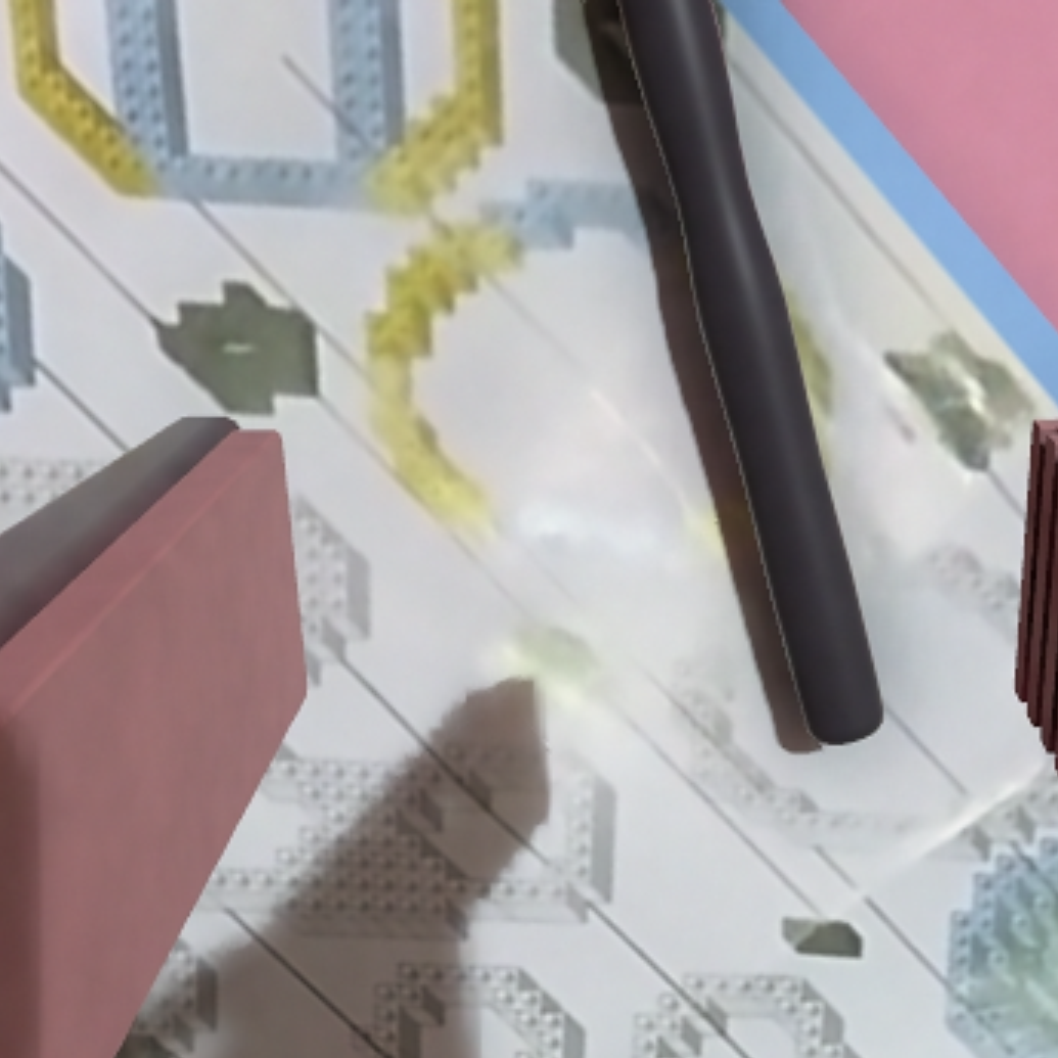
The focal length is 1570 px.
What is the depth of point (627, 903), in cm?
21.3
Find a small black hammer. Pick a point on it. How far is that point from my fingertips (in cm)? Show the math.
Where the fingertips would meet: at (657, 550), depth ≈ 10.9 cm
Small black hammer: at (752, 348), depth ≈ 18.3 cm
Ahead = object depth - fingertip depth = 18.3 - 10.9 = 7.4 cm
Right of the fingertips ≈ 1.1 cm
Down from the fingertips ≈ -2.6 cm
Distance = √(ahead² + right² + down²) = √(7.4² + 1.1² + (-2.6)²) = 7.9 cm
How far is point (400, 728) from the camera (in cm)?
20.6
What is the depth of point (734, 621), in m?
0.202
